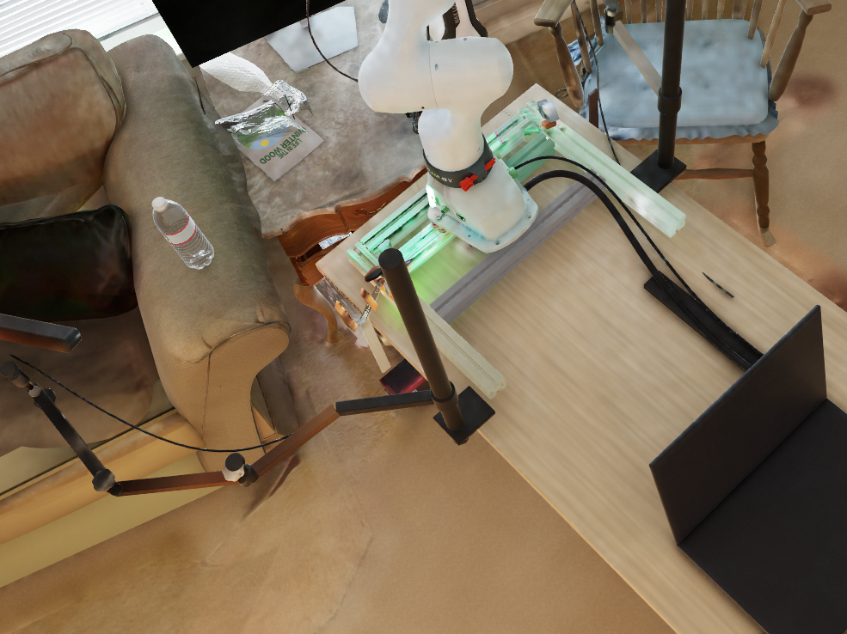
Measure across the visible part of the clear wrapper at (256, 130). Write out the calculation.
Actual size ~ 15.6 cm
Opposite edges: (232, 135), (296, 123)
Size in the image = sqrt((296 - 232)**2 + (135 - 123)**2) = 65 px
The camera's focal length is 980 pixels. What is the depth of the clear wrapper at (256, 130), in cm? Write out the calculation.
Depth = focal length * actual size / size in the image = 980 * 15.6 / 65 = 235.2 cm
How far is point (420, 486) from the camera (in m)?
2.442
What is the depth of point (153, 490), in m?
1.594
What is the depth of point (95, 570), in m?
2.496
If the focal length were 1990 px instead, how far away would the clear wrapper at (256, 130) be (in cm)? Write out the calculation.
Depth = focal length * actual size / size in the image = 1990 * 15.6 / 65 = 477.6 cm
